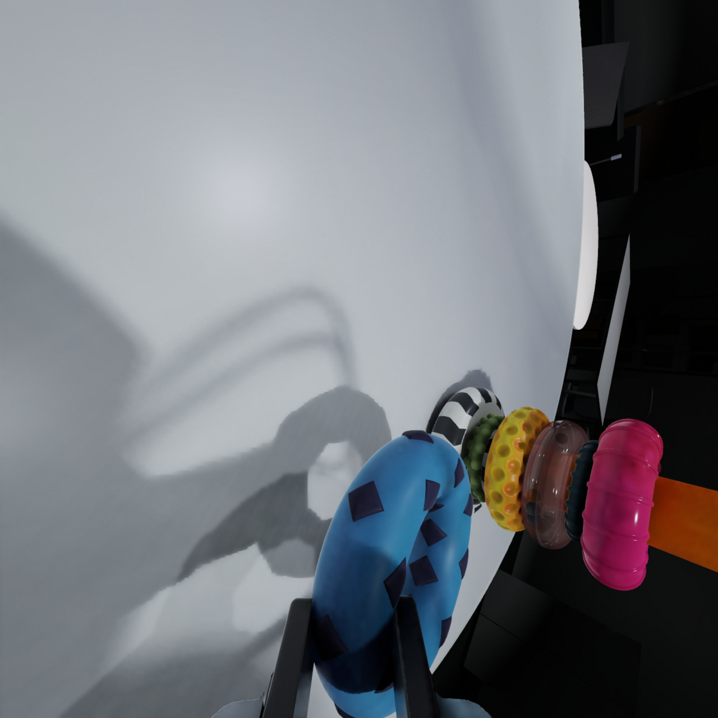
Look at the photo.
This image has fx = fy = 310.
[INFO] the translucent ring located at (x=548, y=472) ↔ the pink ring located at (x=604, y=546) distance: 4.0 centimetres
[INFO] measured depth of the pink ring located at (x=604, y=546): 15.8 centimetres
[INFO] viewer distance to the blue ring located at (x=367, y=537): 9.1 centimetres
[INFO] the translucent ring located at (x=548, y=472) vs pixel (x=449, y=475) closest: Pixel (x=449, y=475)
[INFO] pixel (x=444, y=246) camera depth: 23.8 centimetres
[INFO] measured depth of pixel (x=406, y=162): 19.9 centimetres
